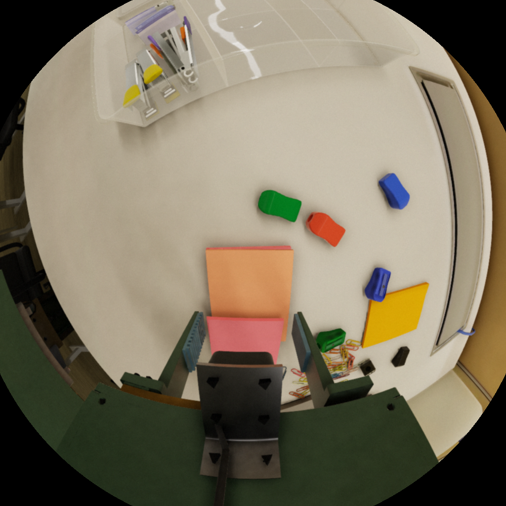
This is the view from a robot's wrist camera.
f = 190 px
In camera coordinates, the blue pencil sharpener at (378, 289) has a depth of 0.17 m.
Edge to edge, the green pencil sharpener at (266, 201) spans 0.02 m.
